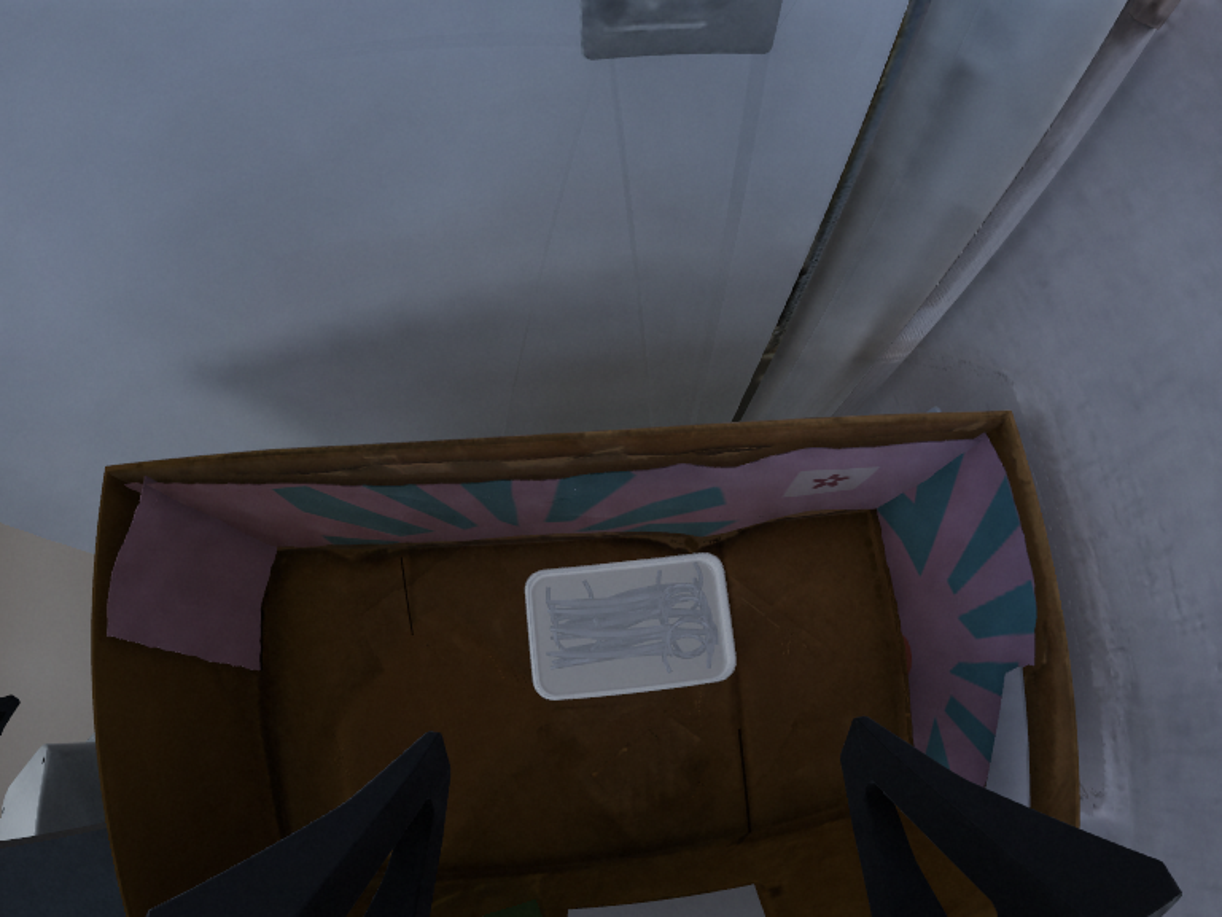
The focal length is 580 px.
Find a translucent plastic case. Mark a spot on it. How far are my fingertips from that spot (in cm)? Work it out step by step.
Where the fingertips would meet: at (648, 754), depth ≈ 11.2 cm
Translucent plastic case: at (667, 639), depth ≈ 21.7 cm
Forward = object depth - fingertip depth = 21.7 - 11.2 = 10.5 cm
Right of the fingertips ≈ 1.4 cm
Down from the fingertips ≈ 0.7 cm
Distance = sqrt(forward^2 + right^2 + down^2) = sqrt(10.5^2 + 1.4^2 + 0.7^2) = 10.6 cm
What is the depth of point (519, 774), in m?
0.22
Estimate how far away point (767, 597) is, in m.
0.24
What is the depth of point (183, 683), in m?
0.18
